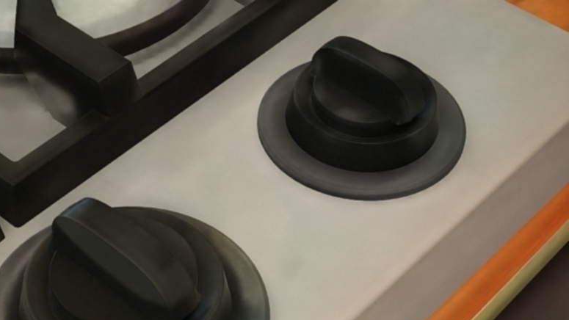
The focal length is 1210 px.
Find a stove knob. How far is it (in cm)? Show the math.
Pixel: (333, 125)
Opposite edges: (295, 82), (434, 140)
Size in the image = √((434 − 295)² + (140 − 82)²) = 151 px
Actual size ≈ 3.6 cm
Depth = focal length × actual size / size in the image = 1210 × 3.6 / 151 = 28.8 cm
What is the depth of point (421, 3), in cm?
32.2
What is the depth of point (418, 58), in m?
0.307
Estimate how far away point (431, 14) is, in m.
0.319
